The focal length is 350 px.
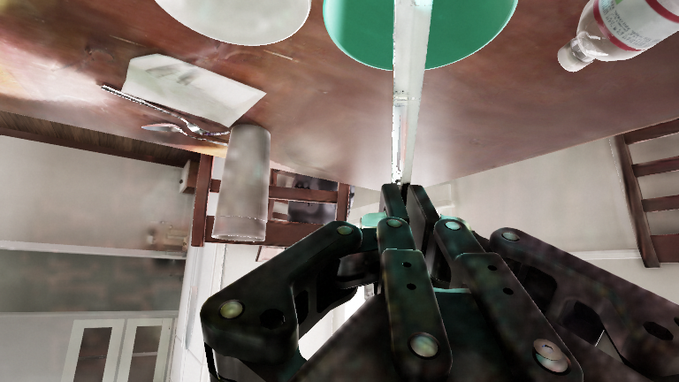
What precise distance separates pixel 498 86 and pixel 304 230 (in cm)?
66.3

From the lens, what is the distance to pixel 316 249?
10.8 cm

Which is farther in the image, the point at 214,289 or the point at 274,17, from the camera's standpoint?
the point at 214,289

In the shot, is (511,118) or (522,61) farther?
(511,118)

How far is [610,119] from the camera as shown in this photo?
0.543 meters

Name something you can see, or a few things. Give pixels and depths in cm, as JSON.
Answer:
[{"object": "spoon", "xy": [171, 128], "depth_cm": 64.1}, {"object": "chair", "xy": [659, 254], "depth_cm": 91.9}, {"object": "white napkin", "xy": [177, 85], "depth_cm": 49.5}, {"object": "tall grey cup", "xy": [242, 164], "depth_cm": 59.0}, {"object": "cutlery", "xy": [203, 132], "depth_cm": 60.9}]

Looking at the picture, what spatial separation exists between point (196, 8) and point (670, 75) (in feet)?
1.804

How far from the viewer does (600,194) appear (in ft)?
3.640

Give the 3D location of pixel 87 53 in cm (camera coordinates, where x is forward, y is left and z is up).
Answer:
(43.4, 31.6, 17.2)

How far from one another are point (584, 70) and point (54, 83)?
2.370 ft

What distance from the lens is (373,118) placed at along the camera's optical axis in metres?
0.576

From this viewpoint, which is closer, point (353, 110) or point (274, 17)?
point (274, 17)

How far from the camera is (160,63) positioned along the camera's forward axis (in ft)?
1.457

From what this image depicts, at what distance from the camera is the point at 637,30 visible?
0.899 feet

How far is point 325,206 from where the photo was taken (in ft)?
6.053

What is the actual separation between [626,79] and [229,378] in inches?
21.90

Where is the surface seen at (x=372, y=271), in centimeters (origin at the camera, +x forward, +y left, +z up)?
(12.3, -1.2, -2.9)

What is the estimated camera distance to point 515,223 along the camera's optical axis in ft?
4.383
